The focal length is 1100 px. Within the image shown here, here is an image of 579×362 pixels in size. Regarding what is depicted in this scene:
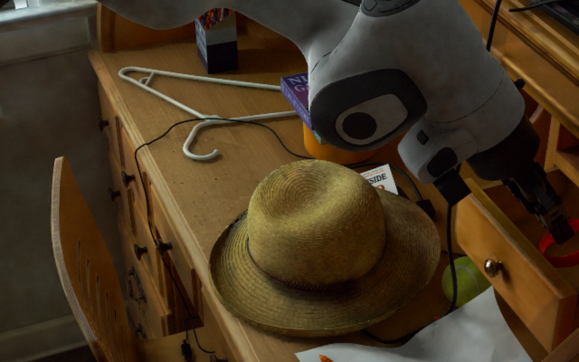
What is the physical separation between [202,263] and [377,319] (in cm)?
26.9

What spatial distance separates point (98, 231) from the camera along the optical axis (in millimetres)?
1686

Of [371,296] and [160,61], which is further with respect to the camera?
[160,61]

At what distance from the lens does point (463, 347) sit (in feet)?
4.284

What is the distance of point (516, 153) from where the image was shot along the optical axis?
1074mm

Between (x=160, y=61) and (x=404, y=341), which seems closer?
(x=404, y=341)

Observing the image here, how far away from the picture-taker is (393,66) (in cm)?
101.0

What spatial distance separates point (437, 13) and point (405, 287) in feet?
1.621

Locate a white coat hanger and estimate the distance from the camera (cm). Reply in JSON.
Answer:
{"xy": [134, 81], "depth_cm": 186.1}

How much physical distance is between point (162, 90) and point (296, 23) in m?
0.772

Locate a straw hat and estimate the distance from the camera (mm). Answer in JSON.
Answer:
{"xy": [289, 255], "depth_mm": 1366}

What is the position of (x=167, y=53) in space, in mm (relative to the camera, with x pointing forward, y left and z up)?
(1953, 216, 225)

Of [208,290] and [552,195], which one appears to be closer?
[552,195]

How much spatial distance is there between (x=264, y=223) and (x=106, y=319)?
1.160 feet

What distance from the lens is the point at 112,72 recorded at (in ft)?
6.239

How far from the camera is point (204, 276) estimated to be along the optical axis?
146.6cm

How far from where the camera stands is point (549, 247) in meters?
1.237

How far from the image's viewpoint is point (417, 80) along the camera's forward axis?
1.017 m

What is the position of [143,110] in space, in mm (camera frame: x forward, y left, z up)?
(1800, 239, 114)
